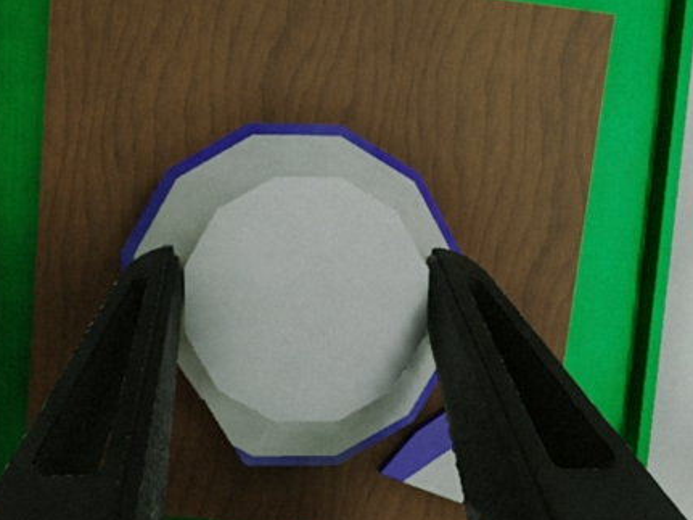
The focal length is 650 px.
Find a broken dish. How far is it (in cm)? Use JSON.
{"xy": [314, 205], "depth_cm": 11.5}
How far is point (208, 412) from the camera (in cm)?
18.2
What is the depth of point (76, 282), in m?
0.18
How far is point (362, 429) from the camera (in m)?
0.14
